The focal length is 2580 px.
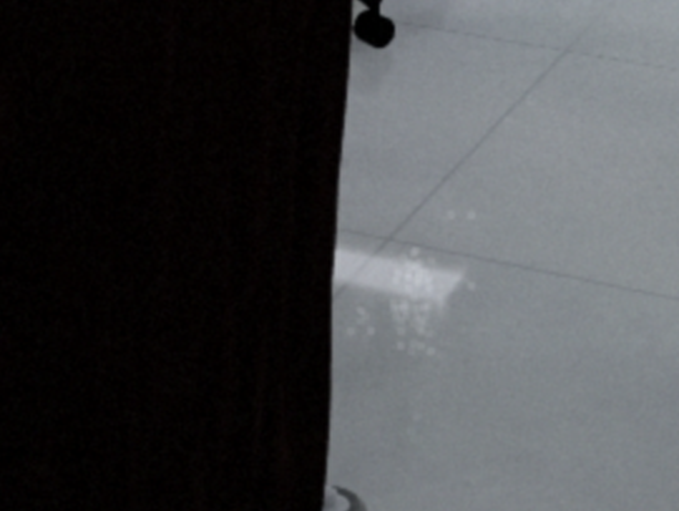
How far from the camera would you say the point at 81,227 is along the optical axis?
7.438 ft

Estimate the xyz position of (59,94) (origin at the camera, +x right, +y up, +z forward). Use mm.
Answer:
(-242, 139, 2225)

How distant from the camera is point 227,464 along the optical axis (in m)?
2.54

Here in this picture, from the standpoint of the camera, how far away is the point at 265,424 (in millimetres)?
2569

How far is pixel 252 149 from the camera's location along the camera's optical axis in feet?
7.83

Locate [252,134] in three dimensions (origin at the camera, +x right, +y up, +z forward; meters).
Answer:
(-0.080, 0.111, 2.379)

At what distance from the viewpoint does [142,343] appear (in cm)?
234.4

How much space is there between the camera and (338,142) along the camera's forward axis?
98.80 inches

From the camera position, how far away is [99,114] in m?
2.21

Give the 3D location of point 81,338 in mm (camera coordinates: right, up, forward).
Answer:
(-232, -75, 2320)

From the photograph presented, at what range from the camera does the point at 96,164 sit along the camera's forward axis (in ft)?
7.31

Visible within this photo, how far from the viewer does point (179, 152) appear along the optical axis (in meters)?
2.30

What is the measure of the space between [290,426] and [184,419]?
193 mm
